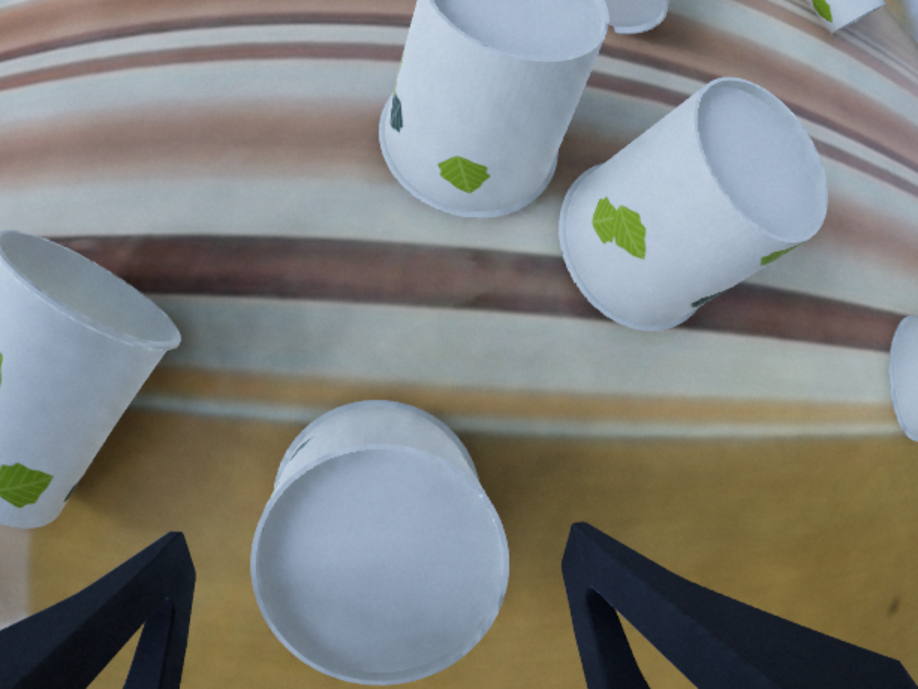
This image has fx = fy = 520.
Lining my fingers up with the point at (x=488, y=6) takes a sideways move of 1.2 inches to the right.
The alignment correction needed for the point at (x=39, y=252) in the gripper frame is 4.8 inches to the left and 2.1 inches up.
The approach depth from the fingertips to the point at (x=488, y=6) is about 2.5 inches.
From the lens, the point at (x=39, y=252) is about 6.2 inches away.
